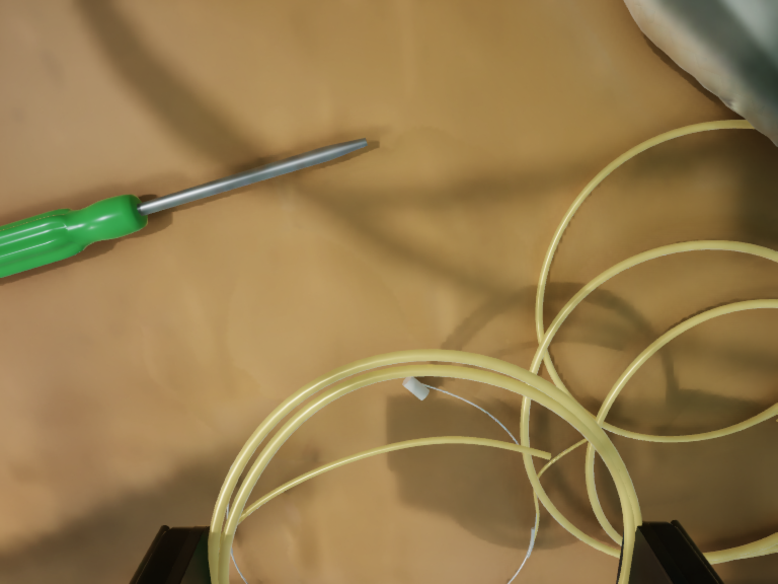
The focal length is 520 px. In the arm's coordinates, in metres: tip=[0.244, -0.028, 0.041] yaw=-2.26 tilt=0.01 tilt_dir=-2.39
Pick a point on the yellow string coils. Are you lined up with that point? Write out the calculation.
Yellow string coils: at (588, 288)
Where the gripper would land: (405, 408)
Gap right in the picture ~ 0.039 m
Gap up in the picture ~ 0.032 m
Picture right, in the arm's axes = (cos(yaw), sin(yaw)) = (cos(-2.26), sin(-2.26)) = (-0.636, -0.772)
Picture up, in the arm's axes = (-sin(yaw), cos(yaw)) = (0.772, -0.636)
Move = gap right * picture right + gap up * picture up = 0.039 * (-0.636, -0.772) + 0.032 * (0.772, -0.636) = (0.000, -0.050) m
Goal = tip + move = (0.244, -0.028) + (0.000, -0.050) = (0.244, -0.078) m
Distance to move = sqrt(0.000**2 + (-0.050)**2) = 0.050 m
Lined up (within 0.02 m)? 0.050 >= 0.02, so no
